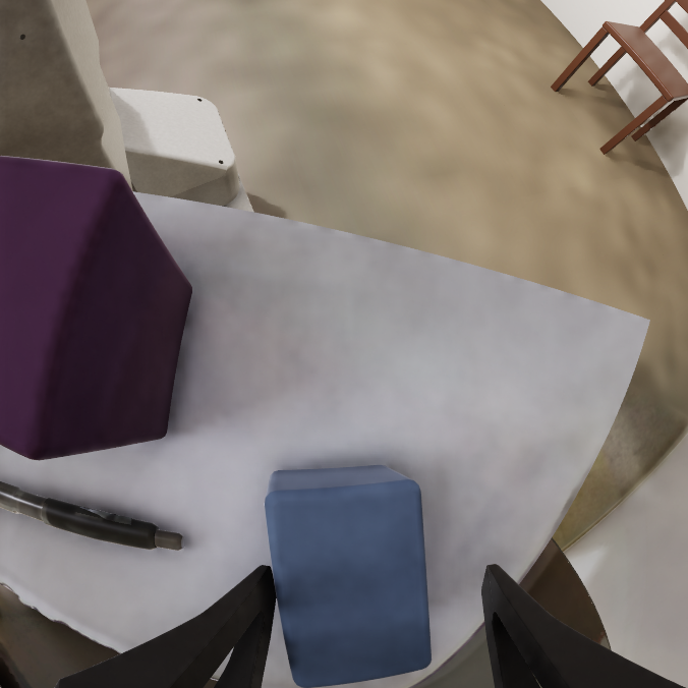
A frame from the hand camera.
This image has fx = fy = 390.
**Question:** What about the black pen, within 4 cm of the jaw tips? (Y/N)
**Answer:** N.

**Question:** How much should the hand move in the plane perpendicular to the gripper's axis to point right at point (273, 416)?
**Answer:** Adjust 3.8 cm to the left and 3.7 cm up.

**Question:** Approach-axis distance from fingertips to point (440, 649), please.
**Answer:** 1.1 cm.

**Question:** In the photo, does point (239, 498) appear to the left of the hand? (Y/N)
**Answer:** Y.

